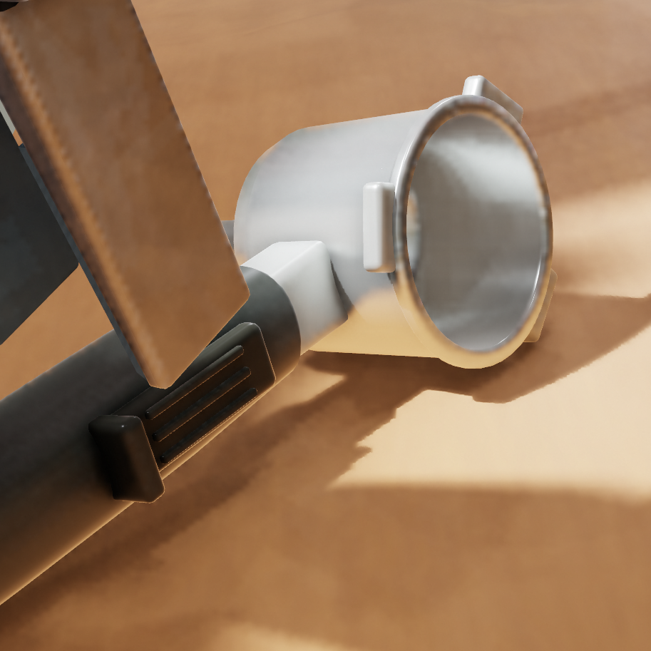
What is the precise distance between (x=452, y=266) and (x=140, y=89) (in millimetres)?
180

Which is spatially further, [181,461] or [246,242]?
[246,242]

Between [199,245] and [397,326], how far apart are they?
4.62 inches

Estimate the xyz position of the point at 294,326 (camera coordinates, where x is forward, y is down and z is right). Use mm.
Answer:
(371, 0, -6)

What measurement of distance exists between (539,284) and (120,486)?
12.2cm

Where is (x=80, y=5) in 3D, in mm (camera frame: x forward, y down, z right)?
(243, -42, -32)

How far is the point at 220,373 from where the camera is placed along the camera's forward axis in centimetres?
34.8

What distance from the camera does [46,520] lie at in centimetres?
31.8

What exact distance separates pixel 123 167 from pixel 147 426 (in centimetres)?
8.7

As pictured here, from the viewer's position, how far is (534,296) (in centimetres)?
40.8

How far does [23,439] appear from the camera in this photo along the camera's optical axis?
319 millimetres

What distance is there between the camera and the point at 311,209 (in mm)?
387

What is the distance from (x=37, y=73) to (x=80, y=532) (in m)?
0.11

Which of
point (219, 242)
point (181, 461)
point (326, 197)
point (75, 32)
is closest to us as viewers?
point (75, 32)

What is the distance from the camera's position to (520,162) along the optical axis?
407 mm

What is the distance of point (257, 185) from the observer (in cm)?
40.1

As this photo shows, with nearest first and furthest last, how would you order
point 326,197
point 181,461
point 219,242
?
point 219,242
point 181,461
point 326,197

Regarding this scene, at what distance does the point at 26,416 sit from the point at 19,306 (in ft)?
0.11

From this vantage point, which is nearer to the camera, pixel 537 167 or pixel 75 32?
pixel 75 32

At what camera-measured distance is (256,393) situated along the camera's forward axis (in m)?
0.35

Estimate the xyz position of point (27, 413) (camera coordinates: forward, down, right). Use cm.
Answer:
(32.4, 1.6, -5.3)

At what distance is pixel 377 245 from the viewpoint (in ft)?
1.20
